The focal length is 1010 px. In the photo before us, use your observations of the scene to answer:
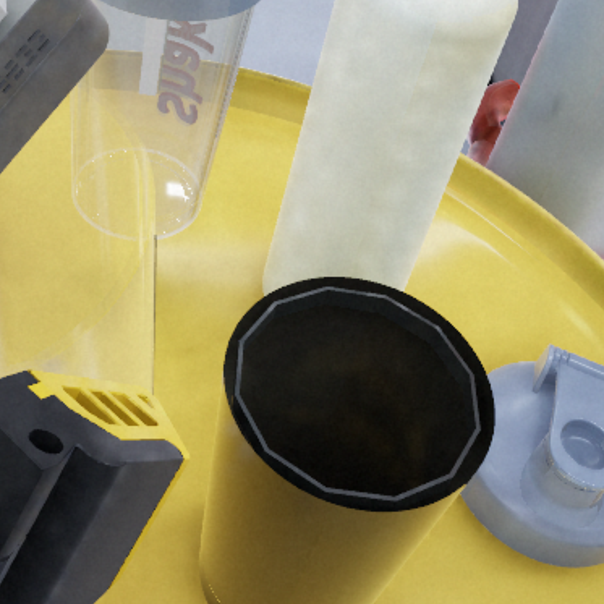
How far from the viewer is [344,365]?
1.264 ft

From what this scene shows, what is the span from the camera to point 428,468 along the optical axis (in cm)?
37.8

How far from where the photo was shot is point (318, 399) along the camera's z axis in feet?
1.315

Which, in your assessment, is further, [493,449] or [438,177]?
[493,449]

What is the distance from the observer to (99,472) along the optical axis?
0.556 feet

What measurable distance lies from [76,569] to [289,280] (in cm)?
29.8

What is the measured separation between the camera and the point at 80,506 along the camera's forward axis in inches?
6.78

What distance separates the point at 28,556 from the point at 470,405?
0.608 feet

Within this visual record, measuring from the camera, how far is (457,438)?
35.6 cm

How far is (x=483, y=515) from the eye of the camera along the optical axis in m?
0.453

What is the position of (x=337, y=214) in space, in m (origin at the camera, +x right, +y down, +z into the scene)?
(0.015, -0.038, 0.430)

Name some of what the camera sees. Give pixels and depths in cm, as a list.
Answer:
- black shaker (355, 433): 40.9 cm

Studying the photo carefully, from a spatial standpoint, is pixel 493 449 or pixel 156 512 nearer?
pixel 156 512

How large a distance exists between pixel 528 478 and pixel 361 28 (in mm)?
203

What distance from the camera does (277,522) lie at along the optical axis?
31.7 centimetres

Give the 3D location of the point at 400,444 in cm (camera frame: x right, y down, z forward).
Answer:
(3.8, 5.4, 39.3)

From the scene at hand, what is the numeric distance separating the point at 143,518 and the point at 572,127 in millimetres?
469
